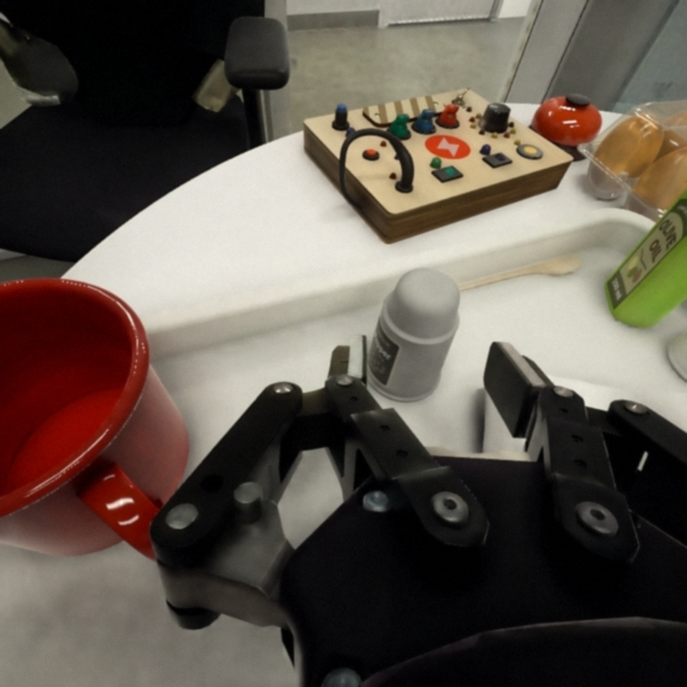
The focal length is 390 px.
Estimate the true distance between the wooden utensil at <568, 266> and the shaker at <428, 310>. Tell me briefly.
Estimated: 18.3 centimetres.

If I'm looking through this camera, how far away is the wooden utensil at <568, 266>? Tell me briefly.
28.9 centimetres, roughly.

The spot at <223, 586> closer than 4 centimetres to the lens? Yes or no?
no

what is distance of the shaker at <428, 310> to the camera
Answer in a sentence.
I'd estimate 16.8 centimetres.

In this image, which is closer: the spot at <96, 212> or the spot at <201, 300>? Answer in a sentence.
Pretty sure it's the spot at <201, 300>.

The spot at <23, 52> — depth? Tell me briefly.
About 75.2 centimetres from the camera.

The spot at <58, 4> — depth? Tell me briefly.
Depth: 74.7 centimetres.

